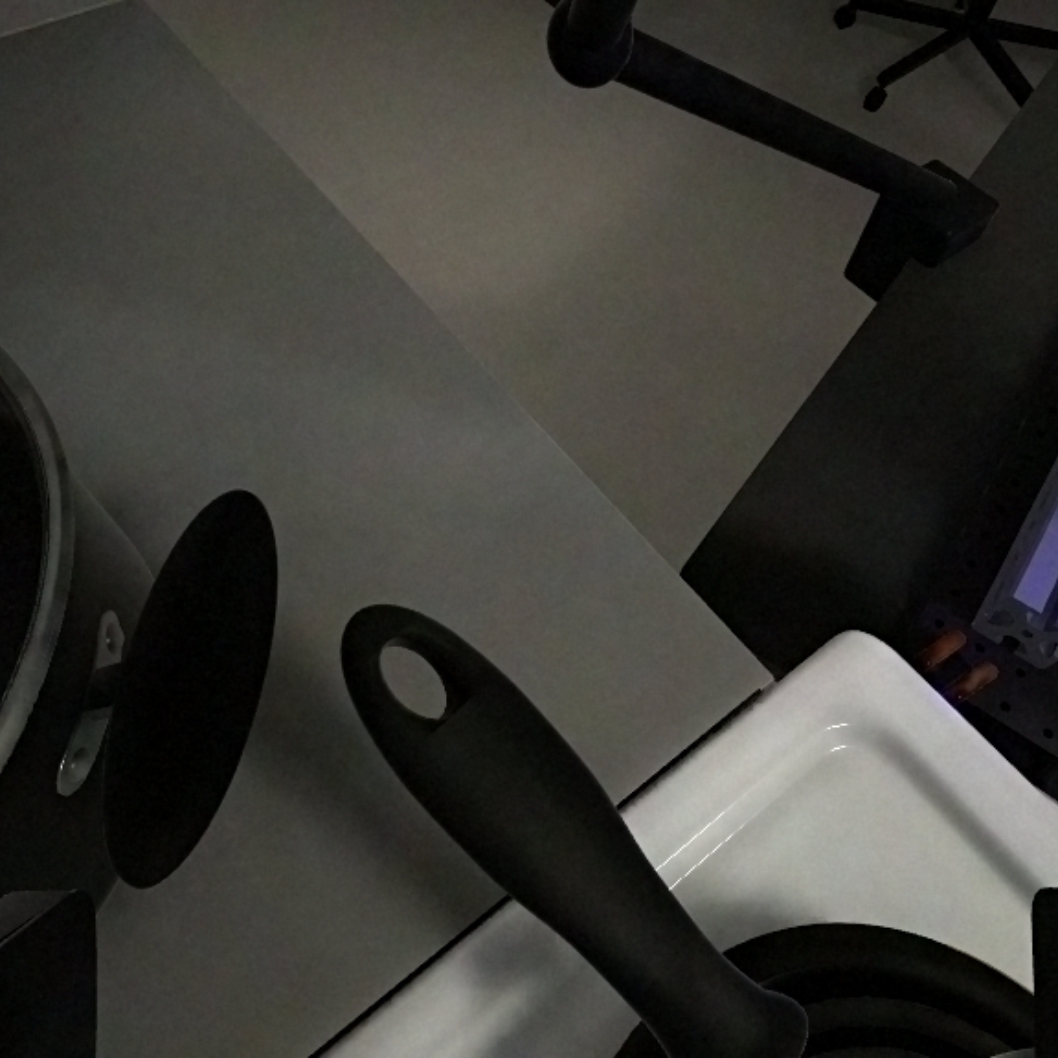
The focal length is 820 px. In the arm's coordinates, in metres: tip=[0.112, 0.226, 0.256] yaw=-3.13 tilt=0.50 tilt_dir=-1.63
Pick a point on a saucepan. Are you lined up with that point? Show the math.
Saucepan: pixel (500, 742)
Where the gripper would land: (521, 978)
Error right in the picture ≈ -0.008 m
Error up in the picture ≈ 0.042 m
Picture right, in the arm's axes = (cos(yaw), sin(yaw)) = (cos(-3.13), sin(-3.13)) = (-1.000, -0.012)
Picture up, in the arm's axes = (-sin(yaw), cos(yaw)) = (0.012, -1.000)
Move = error right · picture right + error up · picture up = -0.008 · (-1.000, -0.012) + 0.042 · (0.012, -1.000) = (0.009, -0.042) m
New position = tip + move = (0.112, 0.226) + (0.009, -0.042) = (0.121, 0.184) m
Length of the move = √(0.009² + (-0.042)²) = 0.043 m
Lined up (within 0.02 m)? 0.043 ≥ 0.02, so no
